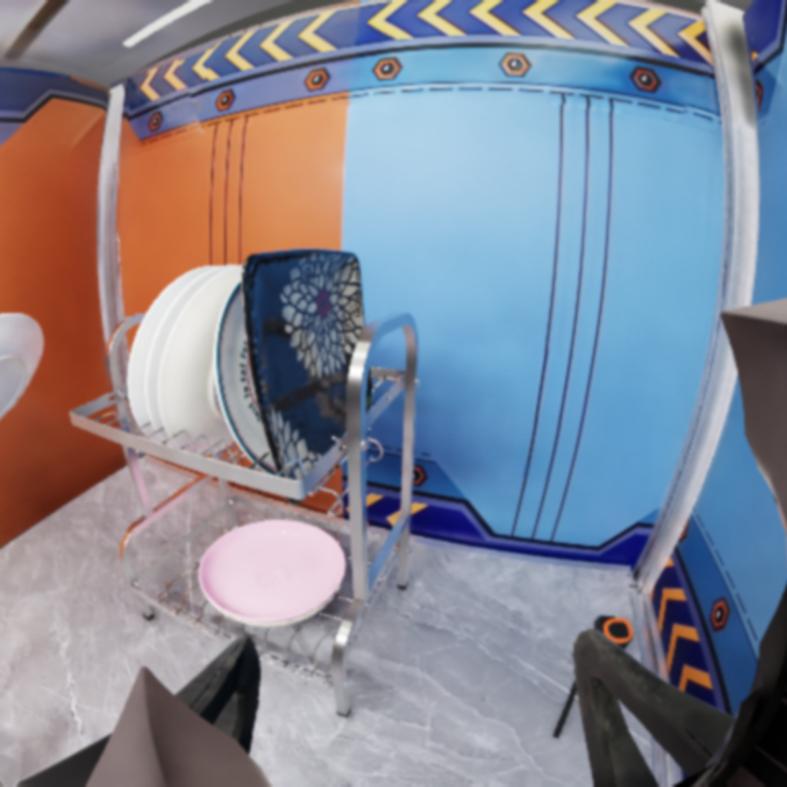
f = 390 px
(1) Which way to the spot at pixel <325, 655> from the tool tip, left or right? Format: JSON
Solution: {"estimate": "left"}
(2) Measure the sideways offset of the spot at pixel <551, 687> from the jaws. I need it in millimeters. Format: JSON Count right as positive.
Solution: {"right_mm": 183}
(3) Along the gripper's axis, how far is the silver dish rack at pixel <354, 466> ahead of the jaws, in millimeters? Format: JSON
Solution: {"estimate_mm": 200}
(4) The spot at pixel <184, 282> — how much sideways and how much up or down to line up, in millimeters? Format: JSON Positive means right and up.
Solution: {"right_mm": -204, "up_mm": 105}
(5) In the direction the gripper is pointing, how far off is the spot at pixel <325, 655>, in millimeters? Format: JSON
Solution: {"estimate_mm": 239}
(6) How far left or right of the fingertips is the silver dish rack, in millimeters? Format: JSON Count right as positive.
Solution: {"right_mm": -41}
